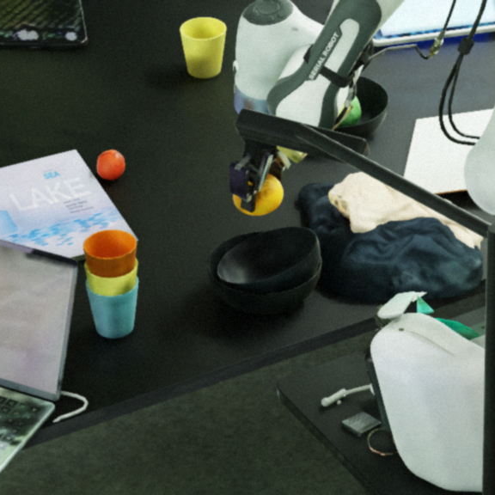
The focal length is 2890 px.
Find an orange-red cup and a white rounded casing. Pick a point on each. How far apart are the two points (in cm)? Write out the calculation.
Orange-red cup: pixel (118, 252), depth ≈ 421.2 cm
White rounded casing: pixel (435, 380), depth ≈ 375.4 cm
Difference across the image ≈ 45.6 cm
Depth difference = 421.2 - 375.4 = 45.8 cm
Distance = √(difference across the image² + depth difference²) = √(45.6² + 45.8²) = 64.6 cm
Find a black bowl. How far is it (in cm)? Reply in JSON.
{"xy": [265, 259], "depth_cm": 433.9}
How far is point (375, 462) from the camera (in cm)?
387.8
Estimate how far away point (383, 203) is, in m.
4.350
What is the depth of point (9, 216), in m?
4.493
